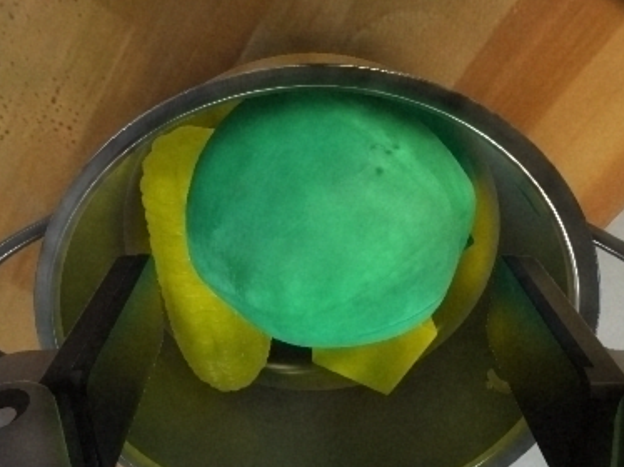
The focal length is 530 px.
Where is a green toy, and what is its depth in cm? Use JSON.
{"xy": [286, 227], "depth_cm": 9.8}
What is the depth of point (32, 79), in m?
0.16
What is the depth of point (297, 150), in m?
0.10
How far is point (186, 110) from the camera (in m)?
0.10
